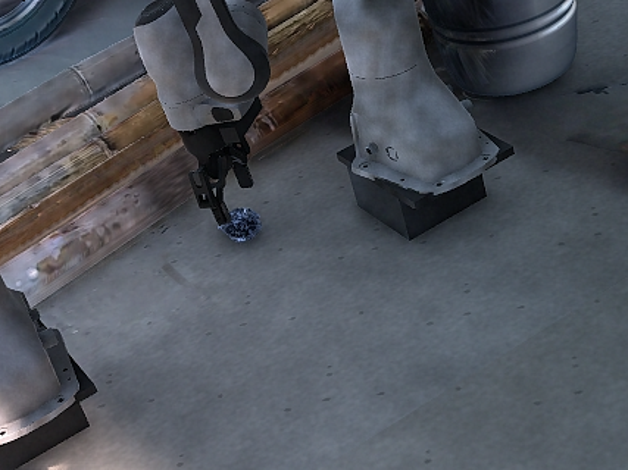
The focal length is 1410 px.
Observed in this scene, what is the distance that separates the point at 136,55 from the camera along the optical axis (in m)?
2.64

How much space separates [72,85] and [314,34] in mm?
469

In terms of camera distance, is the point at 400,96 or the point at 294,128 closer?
the point at 400,96

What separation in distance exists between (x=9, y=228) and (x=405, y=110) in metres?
0.67

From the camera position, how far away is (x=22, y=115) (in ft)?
8.33

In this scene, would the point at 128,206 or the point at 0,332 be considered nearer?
the point at 0,332

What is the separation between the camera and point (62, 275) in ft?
6.92

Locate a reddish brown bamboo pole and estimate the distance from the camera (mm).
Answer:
(175, 188), 2206 mm

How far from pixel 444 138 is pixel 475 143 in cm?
5.3

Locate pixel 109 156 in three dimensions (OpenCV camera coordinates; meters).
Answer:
(-0.344, -0.132, 2.368)

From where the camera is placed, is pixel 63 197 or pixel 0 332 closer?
pixel 0 332

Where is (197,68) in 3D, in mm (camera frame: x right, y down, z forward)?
(-154, -221, 1864)

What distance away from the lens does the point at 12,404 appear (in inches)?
66.91

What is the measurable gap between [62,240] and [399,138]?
1.811 ft

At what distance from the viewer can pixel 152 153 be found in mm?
2281

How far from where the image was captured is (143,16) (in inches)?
75.85

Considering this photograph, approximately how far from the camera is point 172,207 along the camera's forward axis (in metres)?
2.22

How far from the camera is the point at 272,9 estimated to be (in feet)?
8.52
